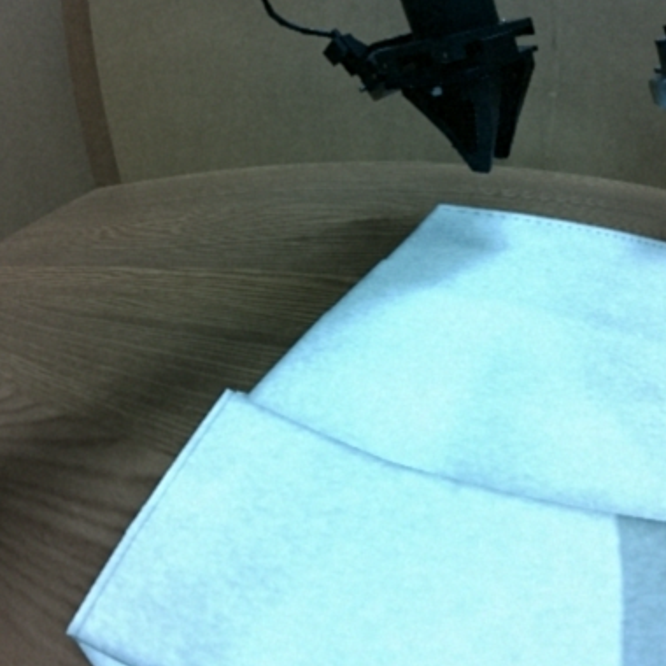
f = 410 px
Can you tell how much farther the camera is from point 4,90 than from point 162,398?
a: 22 centimeters
b: 32 centimeters
c: 70 centimeters
d: 48 centimeters
Answer: b: 32 centimeters
Can you tell how much farther the camera is from point 551,156 than from point 642,616?
a: 19 centimeters
b: 40 centimeters
Answer: b: 40 centimeters
Can you tell how much farther the camera is from point 342,410 than from point 363,510?
a: 4 centimeters
b: 2 centimeters
Answer: a: 4 centimeters
What depth does the camera see point 9,300 at?
a: 296 centimeters
b: 70 centimeters
c: 144 centimeters
d: 34 centimeters
Answer: d: 34 centimeters
how far away is point 551,156 from point 642,616
a: 13 centimeters
b: 56 centimeters
c: 27 centimeters
d: 116 centimeters
Answer: b: 56 centimeters
Length of the straight line joining point 363,510 and point 4,90?
a: 93 centimeters
b: 53 centimeters
Answer: a: 93 centimeters
